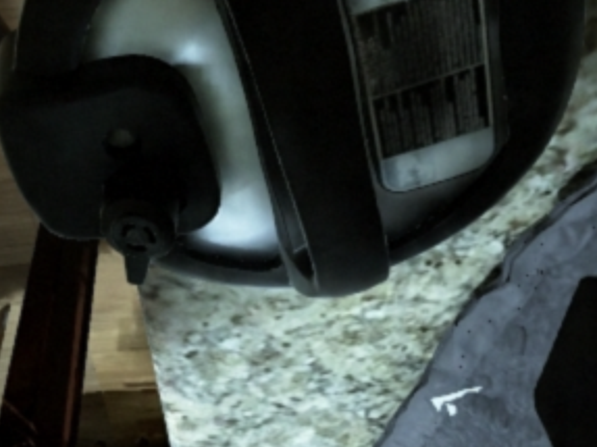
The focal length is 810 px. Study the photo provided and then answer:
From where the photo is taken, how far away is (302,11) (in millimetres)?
242

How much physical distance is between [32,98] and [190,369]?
235 millimetres

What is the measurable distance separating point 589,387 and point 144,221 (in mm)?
219

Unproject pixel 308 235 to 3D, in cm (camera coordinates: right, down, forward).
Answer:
(0.3, 0.4, 28.1)

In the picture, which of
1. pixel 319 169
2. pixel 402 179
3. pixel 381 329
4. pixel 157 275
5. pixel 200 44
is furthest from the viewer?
pixel 381 329

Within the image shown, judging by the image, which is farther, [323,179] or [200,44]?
[200,44]

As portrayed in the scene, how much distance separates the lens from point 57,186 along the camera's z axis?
1.017ft

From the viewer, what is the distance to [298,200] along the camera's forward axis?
0.269m

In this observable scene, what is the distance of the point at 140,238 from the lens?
29.4 cm

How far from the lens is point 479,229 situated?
17.09 inches

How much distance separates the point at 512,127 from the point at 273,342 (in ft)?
0.660

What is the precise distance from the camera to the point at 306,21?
242 millimetres

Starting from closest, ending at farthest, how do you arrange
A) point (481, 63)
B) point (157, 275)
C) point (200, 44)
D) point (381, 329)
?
point (200, 44)
point (481, 63)
point (157, 275)
point (381, 329)

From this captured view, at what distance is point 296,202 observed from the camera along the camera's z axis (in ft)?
0.887

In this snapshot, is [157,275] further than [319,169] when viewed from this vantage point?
Yes

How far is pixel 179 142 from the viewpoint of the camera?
297mm

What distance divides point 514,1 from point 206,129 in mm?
119

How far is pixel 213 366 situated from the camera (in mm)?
478

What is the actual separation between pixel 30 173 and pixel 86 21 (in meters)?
0.069

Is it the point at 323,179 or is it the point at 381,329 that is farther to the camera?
the point at 381,329

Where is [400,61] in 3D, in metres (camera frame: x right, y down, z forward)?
(0.037, -0.060, 0.302)

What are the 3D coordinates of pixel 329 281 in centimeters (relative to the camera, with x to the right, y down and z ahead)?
(1.1, 2.2, 30.7)

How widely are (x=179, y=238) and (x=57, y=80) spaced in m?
0.097
